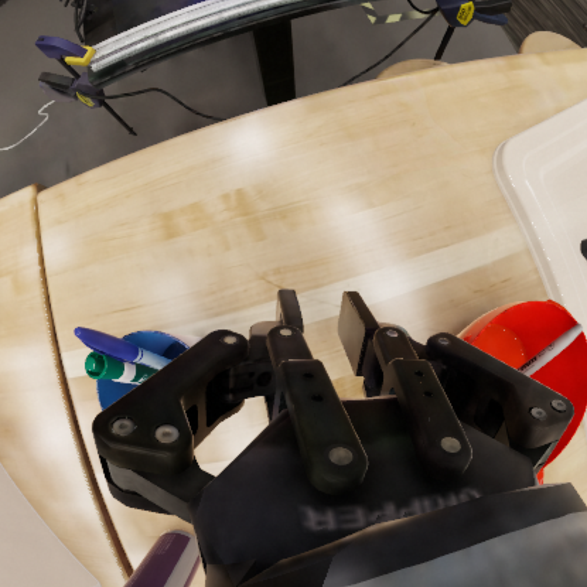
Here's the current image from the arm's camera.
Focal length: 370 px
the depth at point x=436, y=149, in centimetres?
32.0
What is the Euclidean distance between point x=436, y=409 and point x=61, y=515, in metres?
0.431
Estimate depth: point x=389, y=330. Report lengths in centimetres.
13.0
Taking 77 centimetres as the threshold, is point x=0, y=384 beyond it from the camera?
nope
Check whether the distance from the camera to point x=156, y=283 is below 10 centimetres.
nope
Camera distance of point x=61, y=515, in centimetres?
31.3
